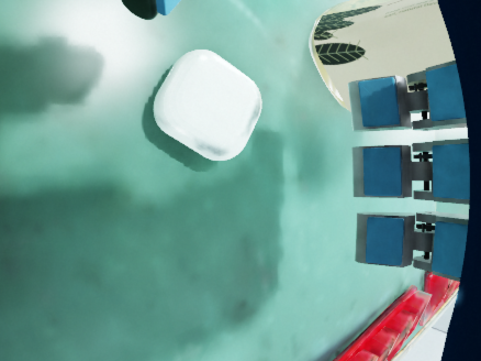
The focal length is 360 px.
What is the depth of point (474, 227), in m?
0.013
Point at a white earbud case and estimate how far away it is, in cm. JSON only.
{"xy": [215, 93], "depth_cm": 16.6}
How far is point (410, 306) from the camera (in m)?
0.313
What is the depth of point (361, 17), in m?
0.183
